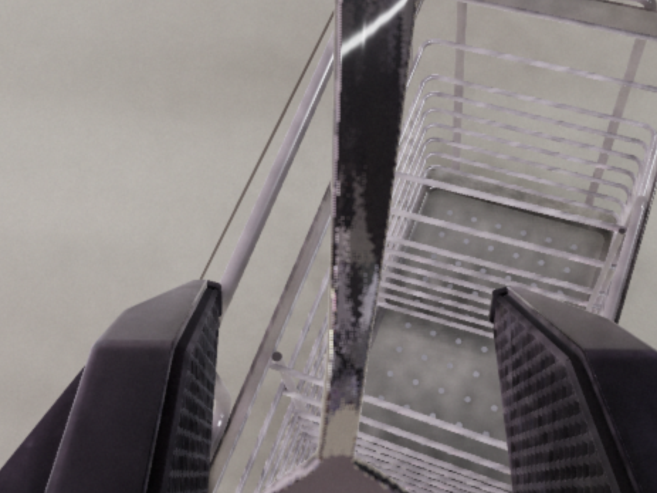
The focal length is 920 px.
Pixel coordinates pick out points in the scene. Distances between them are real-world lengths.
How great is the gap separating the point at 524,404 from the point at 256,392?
6.05 inches

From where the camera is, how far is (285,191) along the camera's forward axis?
42.5cm

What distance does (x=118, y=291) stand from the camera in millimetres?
411

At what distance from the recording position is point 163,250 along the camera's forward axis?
41.8 cm

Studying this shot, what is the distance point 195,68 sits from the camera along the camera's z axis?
463 mm

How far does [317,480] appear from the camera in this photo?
12.2 centimetres

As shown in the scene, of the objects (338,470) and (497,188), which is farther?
(497,188)

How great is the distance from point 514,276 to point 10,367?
0.221 m

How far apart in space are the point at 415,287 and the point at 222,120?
0.453ft

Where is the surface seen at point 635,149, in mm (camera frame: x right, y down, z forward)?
(136, -43, 416)

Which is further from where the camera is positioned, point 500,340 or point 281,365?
point 281,365

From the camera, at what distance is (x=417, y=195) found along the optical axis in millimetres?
377

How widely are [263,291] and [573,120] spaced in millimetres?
162

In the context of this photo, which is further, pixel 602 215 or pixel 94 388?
pixel 602 215

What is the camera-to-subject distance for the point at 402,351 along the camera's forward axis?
362mm

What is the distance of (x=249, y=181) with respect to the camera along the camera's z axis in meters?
0.430

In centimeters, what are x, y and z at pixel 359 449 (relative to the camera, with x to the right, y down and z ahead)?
(1.0, 6.5, 29.2)

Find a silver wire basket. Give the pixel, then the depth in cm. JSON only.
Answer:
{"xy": [409, 380], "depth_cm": 35.6}
